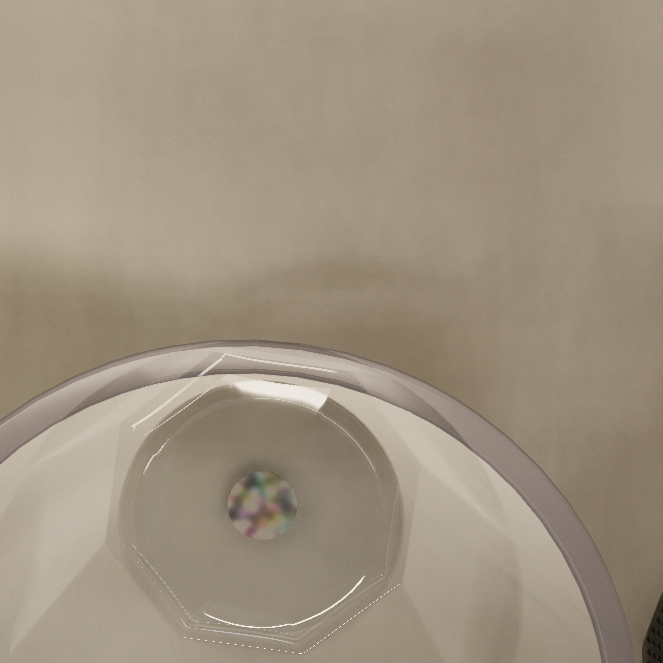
### Pixel 161,306 is how far from the camera?
Approximately 15.3 cm

### So how far away from us is pixel 549,430 in this picture?
Approximately 15.7 cm

### Tell me the distance between pixel 248,2 and pixel 282,12.
Approximately 0.5 cm

### Give the 3D distance separating pixel 161,306 and pixel 303,114.
Approximately 3.5 cm

### how far is pixel 218,196 from pixel 514,300 in real life
Approximately 4.7 cm

### Could you check if pixel 218,196 is closer to the camera than 6.4 cm?
Nope

### Tell me how far into the scene pixel 248,2 sits, measured from the camera.
Approximately 15.0 cm

